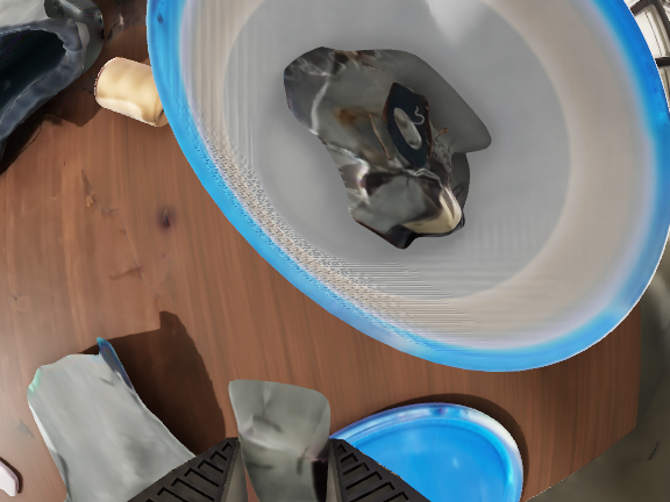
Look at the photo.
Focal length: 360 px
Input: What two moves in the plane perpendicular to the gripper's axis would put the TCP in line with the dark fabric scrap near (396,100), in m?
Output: Right by 0.056m, up by 0.133m
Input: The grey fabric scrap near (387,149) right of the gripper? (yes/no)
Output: Yes
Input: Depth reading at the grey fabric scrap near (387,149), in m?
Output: 0.176m
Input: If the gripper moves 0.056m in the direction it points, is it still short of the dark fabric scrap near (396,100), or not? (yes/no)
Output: Yes
